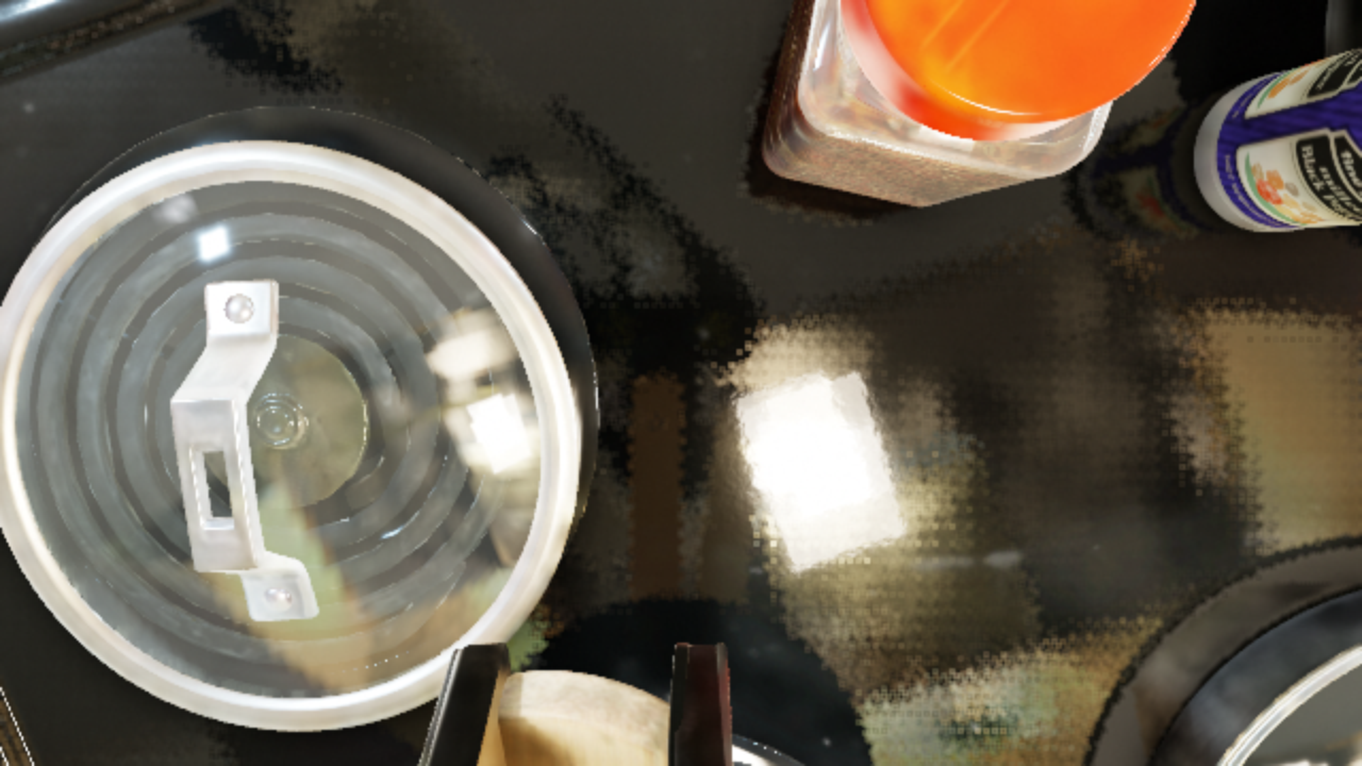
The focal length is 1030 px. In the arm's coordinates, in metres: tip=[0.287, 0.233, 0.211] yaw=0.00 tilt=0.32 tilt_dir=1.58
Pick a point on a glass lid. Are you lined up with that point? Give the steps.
Glass lid: at (360, 428)
Going straight down, the gripper lands at: (642, 462)
Error right in the image ≈ -0.079 m
Error up in the image ≈ 0.015 m
Image right, in the arm's axes = (cos(yaw), sin(yaw)) = (cos(0.00), sin(0.00)) = (1.000, 0.000)
Image up, in the arm's axes = (-sin(yaw), cos(yaw)) = (0.000, 1.000)
Move = error right × image right + error up × image up = -0.079 × (1.000, 0.000) + 0.015 × (0.000, 1.000) = (-0.079, 0.015) m
Goal = tip + move = (0.287, 0.233) + (-0.079, 0.015) = (0.208, 0.248) m
Length of the move = √((-0.079)² + 0.015²) = 0.080 m
Lined up (within 0.02 m)? 0.080 ≥ 0.02, so no
